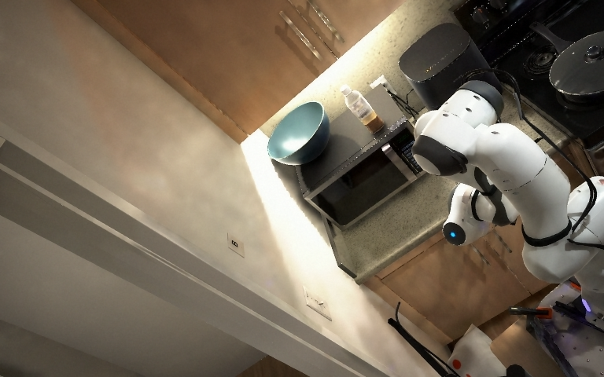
The range from the camera to the door seen at column 466, row 276 is 181cm.
The depth of the blue bowl seen at column 296, row 148 minus the depth of the bottle seen at column 363, row 115 comes out to 32cm.
Between pixel column 200, row 5 and pixel column 252, row 111, the one more in the foreground is pixel column 200, row 5.
In this photo, of pixel column 195, row 181 and pixel column 419, row 86, the more distant one is pixel column 419, row 86.
Depth-wise, of pixel column 64, row 250 and pixel column 207, row 75, the nearer is pixel column 207, row 75.
The range from the camera to the black frying pan seen at column 560, row 49 is 148cm.
Along the camera's viewing axis, pixel column 126, row 123 is 105cm out.
